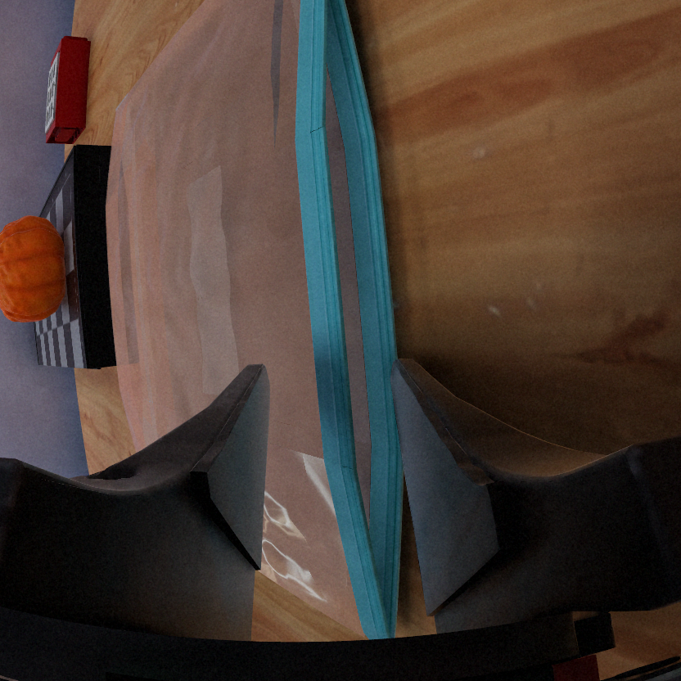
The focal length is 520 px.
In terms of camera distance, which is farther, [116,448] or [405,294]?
[116,448]

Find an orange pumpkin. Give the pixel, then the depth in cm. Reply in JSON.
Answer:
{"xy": [28, 246], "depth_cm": 32.4}

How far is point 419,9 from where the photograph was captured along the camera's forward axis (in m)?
0.129

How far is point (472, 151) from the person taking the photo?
0.125 meters

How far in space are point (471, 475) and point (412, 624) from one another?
125mm

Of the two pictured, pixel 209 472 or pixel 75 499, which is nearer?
pixel 75 499

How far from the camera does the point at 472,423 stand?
0.303 ft

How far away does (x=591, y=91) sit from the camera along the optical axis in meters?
0.097

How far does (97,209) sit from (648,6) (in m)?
0.341

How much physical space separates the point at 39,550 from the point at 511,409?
114 mm

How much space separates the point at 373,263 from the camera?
0.156 m

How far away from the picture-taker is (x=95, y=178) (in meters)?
0.326

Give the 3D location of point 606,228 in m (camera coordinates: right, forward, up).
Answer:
(0.058, 0.102, 0.023)

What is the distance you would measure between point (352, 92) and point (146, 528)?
13.8cm

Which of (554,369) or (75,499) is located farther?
(554,369)

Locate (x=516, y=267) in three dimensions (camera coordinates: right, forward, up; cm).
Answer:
(4.3, 12.1, 1.7)

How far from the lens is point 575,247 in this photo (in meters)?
0.108

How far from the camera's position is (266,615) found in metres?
0.250
